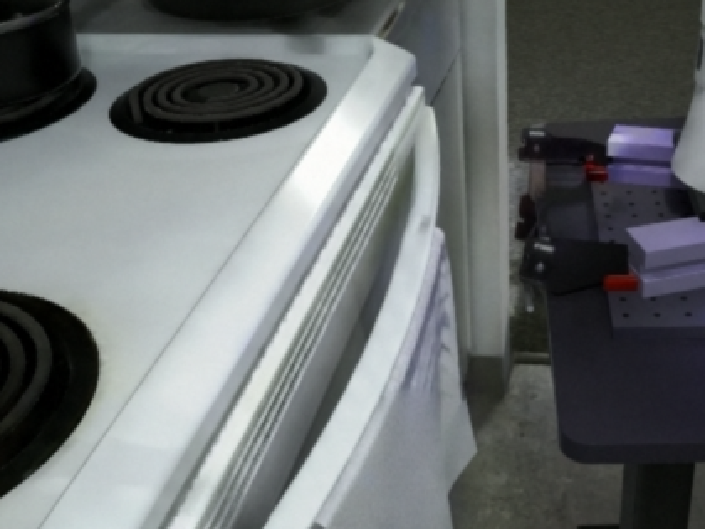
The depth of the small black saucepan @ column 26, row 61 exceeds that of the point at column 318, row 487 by 12.8 inches.
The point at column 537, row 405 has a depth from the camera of 75.3 inches.
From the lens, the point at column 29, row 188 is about 30.3 inches away.
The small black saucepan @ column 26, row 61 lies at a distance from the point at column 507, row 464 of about 46.6 inches.
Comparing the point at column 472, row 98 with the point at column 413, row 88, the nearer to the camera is the point at column 413, row 88.
